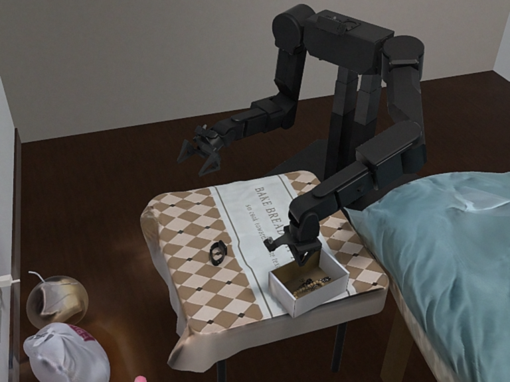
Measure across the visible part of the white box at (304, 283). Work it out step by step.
True span ≈ 20.1 cm
Edges: (275, 298), (341, 265)
Span in the image = √((341 − 275)² + (298 − 265)²) = 74 px
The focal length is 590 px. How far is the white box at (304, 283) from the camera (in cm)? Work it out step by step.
Distance = focal length × true span ÷ span in the image = 590 × 20.1 ÷ 74 = 160.3 cm
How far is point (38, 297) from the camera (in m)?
1.994
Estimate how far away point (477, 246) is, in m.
1.615
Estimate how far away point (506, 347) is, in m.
1.336
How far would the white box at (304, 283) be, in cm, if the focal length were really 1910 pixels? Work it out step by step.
Distance = focal length × true span ÷ span in the image = 1910 × 20.1 ÷ 74 = 518.8 cm
